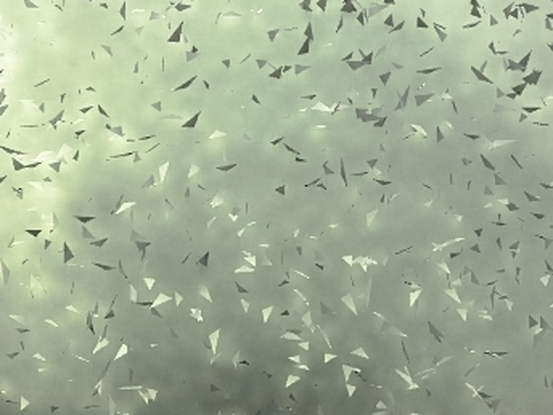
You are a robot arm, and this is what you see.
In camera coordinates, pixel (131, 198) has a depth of 3 inches.
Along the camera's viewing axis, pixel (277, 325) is 3 inches out.
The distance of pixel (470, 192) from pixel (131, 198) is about 1 inch.
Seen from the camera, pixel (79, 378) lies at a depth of 3 inches.
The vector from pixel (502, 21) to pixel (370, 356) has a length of 1 inch.
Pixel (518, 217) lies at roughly 3 inches from the camera.
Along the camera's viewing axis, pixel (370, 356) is 3 inches out.
